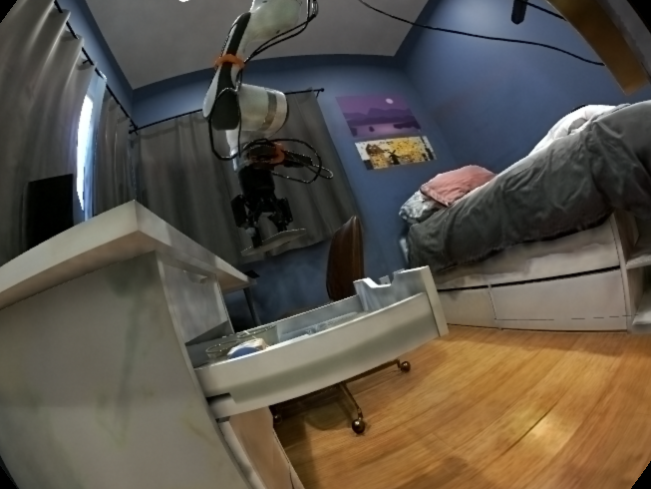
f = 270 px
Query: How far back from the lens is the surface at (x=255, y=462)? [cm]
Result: 28.1 cm.
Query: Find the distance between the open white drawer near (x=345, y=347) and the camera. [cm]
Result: 31.5 cm.
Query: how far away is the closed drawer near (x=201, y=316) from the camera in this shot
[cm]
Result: 39.1 cm.
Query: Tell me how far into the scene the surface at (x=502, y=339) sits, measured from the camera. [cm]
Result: 112.7 cm.
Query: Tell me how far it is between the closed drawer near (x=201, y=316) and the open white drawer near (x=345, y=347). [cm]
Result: 23.5 cm.
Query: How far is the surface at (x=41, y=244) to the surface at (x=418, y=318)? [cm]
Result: 48.8 cm.
